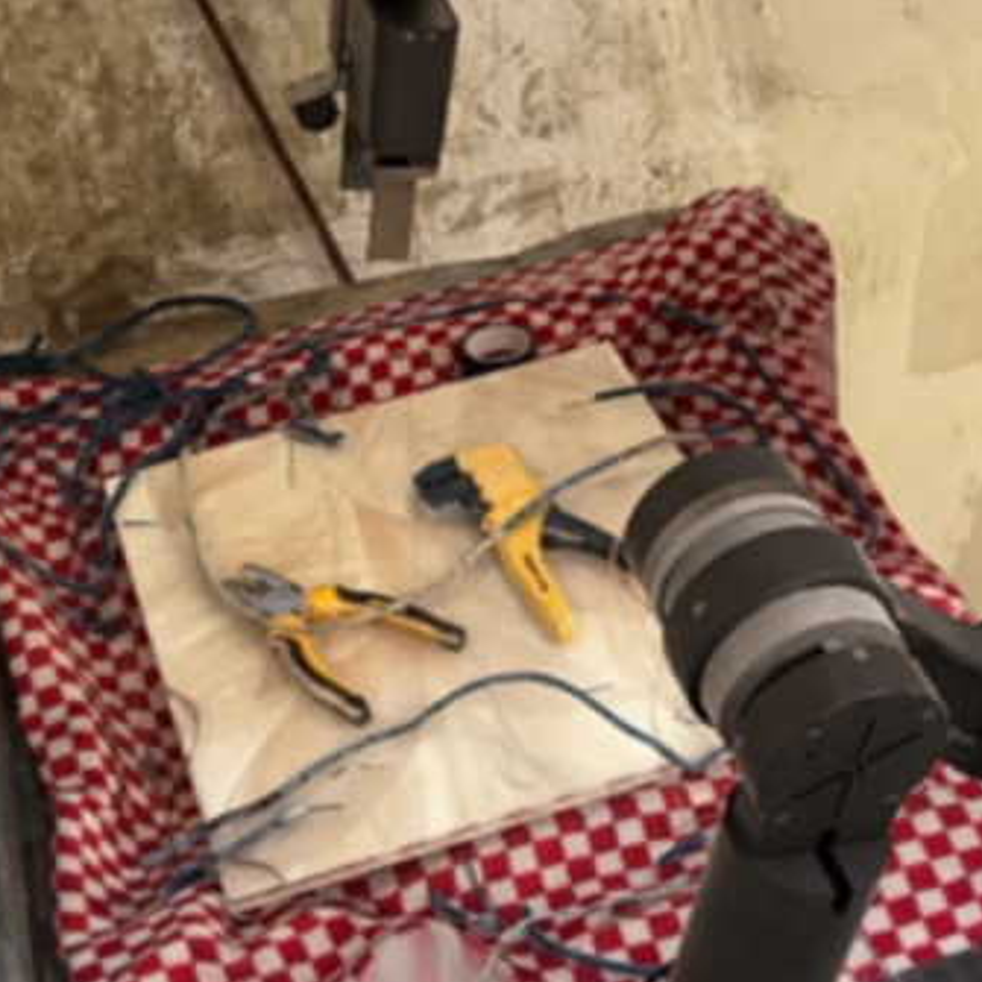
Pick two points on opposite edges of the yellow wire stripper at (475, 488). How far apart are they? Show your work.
True size ~ 6.5 cm
Edges: (429, 518), (521, 459)
Apparent size = sqrt((521 - 429)**2 + (518 - 459)**2) = 109 px
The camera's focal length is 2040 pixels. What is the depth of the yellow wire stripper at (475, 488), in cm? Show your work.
Distance from the camera = focal length * true size / apparent size = 2040 * 6.5 / 109 = 121.7 cm
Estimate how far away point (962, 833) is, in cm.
98.9
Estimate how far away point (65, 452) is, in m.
1.316
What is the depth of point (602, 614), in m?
1.115
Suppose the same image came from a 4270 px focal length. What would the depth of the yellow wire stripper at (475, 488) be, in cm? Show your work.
Distance from the camera = focal length * true size / apparent size = 4270 * 6.5 / 109 = 254.6 cm
